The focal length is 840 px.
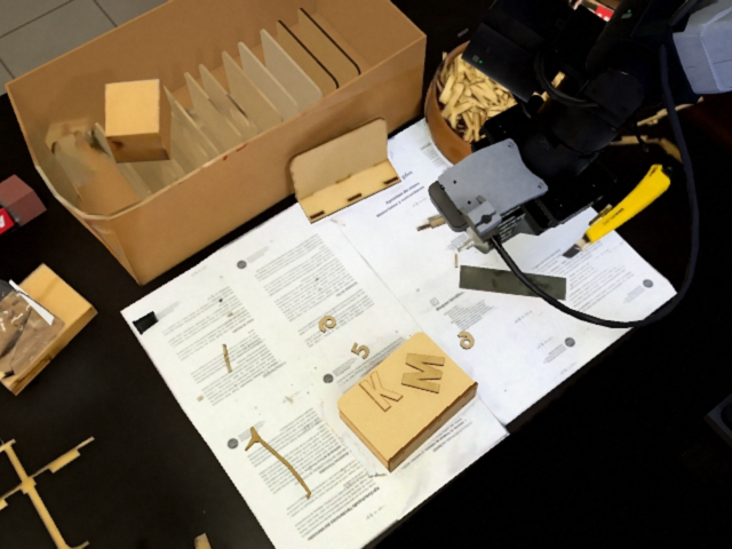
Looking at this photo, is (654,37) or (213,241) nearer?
(654,37)

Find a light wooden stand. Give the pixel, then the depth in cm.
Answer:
(321,191), 81.4 cm

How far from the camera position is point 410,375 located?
2.303 feet

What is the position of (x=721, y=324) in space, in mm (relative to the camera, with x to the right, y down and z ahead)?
(561, 79, 1315)

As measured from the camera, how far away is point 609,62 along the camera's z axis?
1.684ft

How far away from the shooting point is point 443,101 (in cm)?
82.2

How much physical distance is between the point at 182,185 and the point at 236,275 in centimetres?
11.8

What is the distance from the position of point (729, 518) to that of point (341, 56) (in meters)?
0.692

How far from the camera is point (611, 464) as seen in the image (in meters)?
1.008

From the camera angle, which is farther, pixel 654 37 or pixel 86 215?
pixel 86 215

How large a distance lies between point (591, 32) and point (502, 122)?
0.404ft

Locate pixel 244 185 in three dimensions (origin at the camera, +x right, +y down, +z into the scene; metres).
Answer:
(-0.109, -0.079, 0.754)

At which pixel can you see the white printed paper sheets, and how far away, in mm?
(289, 280), 775 mm

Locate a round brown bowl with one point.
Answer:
(459,148)

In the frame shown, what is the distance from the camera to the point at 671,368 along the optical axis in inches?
41.81

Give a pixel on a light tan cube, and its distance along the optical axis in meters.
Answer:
[125,125], 0.715 meters

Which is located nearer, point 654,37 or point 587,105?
point 654,37

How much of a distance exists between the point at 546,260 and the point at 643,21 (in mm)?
311

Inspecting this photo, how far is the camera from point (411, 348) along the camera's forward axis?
2.353 ft

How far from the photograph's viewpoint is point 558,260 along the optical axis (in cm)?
78.3

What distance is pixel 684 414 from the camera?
1.035 meters
